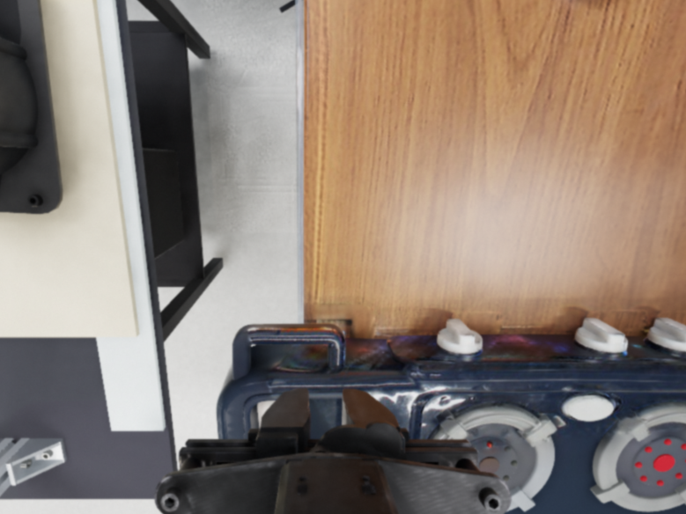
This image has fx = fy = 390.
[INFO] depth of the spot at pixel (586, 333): 26.5 cm
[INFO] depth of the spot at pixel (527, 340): 26.9 cm
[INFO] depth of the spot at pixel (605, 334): 25.4 cm
